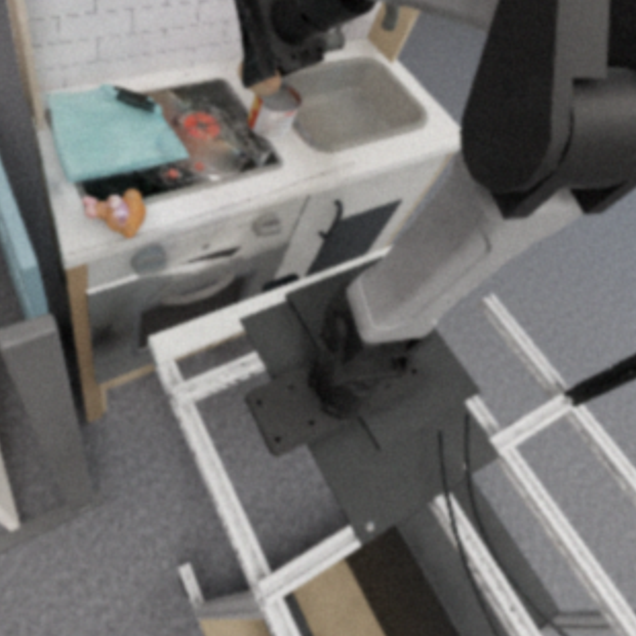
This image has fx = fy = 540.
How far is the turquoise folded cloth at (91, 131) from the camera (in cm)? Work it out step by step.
Real size ~ 14.4 cm
Opposite edges: (53, 139), (163, 118)
Size in the image = sqrt((163 - 53)**2 + (139 - 118)**2) = 112 px
Depth = focal length * real size / size in the image = 540 * 14.4 / 112 = 69.4 cm
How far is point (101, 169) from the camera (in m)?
0.667
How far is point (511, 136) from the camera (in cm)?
26.0
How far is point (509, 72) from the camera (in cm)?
25.9
